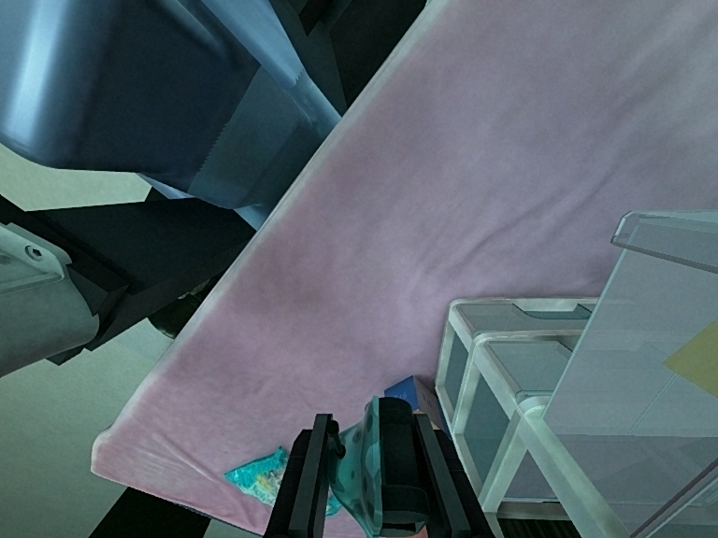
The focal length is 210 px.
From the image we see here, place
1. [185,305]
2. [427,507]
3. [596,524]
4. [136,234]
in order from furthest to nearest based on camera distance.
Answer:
[185,305], [136,234], [596,524], [427,507]

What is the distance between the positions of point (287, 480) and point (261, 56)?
2.219 ft

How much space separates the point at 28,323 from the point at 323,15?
1.291ft

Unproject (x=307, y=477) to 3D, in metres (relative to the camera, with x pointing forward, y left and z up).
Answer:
(0.066, 0.016, -0.066)

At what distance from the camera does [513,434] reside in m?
0.142

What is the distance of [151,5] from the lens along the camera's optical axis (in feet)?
0.599

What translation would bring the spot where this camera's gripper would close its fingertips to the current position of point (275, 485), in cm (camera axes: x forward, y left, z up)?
(28.9, 15.7, -31.9)

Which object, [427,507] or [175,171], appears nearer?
[427,507]

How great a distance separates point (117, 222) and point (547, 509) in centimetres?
61.0

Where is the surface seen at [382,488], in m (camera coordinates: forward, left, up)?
(0.062, -0.007, -0.066)

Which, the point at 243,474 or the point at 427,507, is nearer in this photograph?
the point at 427,507

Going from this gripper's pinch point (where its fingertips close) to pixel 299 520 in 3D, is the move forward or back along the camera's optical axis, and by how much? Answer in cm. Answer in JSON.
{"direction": "back", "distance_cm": 3.1}

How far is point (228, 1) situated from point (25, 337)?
65.4cm

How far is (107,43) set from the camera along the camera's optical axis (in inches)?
6.91

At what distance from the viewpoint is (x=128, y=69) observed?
0.197 m

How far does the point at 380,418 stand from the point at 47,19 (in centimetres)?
35.4

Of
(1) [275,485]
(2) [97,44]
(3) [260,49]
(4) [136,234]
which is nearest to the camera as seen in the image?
(2) [97,44]

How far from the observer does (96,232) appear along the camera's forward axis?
0.279 meters

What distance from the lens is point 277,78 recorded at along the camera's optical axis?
0.454m

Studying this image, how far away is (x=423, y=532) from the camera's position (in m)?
0.368

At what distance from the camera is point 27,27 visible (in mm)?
156

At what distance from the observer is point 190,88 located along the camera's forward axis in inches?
10.12

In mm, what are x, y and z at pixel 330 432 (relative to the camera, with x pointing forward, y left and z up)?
(64, 9, -51)

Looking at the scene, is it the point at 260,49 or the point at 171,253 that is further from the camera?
the point at 260,49

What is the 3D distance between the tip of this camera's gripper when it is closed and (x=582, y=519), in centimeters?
10.9

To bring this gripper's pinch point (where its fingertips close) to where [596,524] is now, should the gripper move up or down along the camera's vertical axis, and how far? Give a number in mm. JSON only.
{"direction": "down", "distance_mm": 39}

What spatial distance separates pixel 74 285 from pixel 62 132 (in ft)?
0.516
